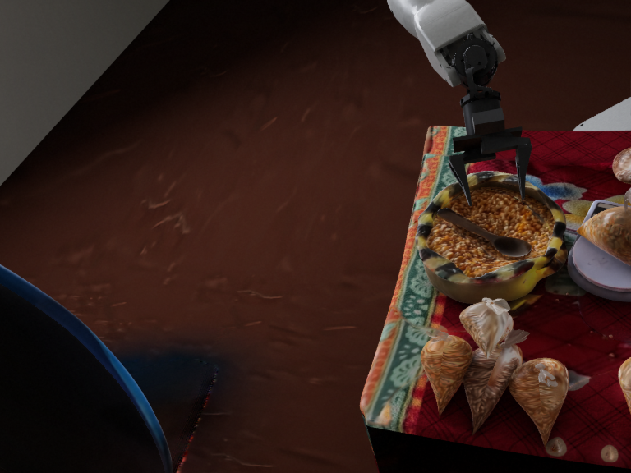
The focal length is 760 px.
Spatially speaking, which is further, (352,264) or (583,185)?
(352,264)

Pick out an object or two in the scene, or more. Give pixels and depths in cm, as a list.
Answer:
- dark brown spoon [512,246]: 127.5 cm

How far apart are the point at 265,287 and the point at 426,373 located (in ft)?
4.564

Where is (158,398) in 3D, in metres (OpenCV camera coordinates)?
(-0.455, 0.469, 2.190)

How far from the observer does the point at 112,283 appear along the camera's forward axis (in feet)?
8.639

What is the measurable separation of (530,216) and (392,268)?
107.1 centimetres

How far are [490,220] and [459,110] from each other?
67.47 inches

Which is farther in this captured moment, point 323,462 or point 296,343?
point 296,343

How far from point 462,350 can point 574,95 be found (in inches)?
81.49

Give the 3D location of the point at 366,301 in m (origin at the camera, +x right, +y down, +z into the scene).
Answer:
(0.156, 0.198, 2.296)

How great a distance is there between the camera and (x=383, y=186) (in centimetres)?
270.6

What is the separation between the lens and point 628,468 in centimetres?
98.4

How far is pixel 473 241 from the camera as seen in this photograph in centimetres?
129.8

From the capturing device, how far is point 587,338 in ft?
3.769

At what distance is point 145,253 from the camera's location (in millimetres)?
2722

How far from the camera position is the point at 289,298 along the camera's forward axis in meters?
2.382

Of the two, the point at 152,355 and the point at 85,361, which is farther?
the point at 152,355

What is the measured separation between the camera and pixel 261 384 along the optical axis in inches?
84.39
